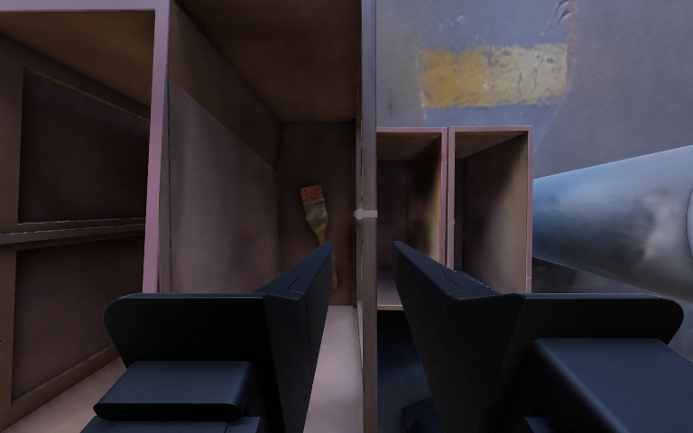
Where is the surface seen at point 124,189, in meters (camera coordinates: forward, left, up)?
(0.229, 0.230, 0.028)

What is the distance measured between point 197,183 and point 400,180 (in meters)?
0.43

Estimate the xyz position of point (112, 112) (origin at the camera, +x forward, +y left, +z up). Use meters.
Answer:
(0.217, 0.230, 0.102)

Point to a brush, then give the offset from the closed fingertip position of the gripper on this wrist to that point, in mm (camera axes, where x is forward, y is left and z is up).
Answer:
(309, 197), offset (187, 58, 44)

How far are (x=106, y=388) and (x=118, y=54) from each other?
10.30 inches

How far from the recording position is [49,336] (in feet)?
0.57

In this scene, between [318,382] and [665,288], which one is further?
[665,288]

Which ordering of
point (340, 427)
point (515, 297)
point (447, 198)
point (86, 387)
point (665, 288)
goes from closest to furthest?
1. point (515, 297)
2. point (340, 427)
3. point (86, 387)
4. point (447, 198)
5. point (665, 288)

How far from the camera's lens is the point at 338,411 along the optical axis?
0.14 meters

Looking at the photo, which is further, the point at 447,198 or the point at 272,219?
the point at 447,198

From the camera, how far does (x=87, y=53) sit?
15.7cm

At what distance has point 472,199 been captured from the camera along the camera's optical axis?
46.4cm

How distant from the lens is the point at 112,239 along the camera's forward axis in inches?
8.60

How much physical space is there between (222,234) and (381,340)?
0.41 m

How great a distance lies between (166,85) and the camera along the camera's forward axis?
0.402ft

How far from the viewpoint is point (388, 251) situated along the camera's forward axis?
1.666 ft

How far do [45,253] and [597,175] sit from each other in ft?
2.70

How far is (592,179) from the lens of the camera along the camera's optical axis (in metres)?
0.47
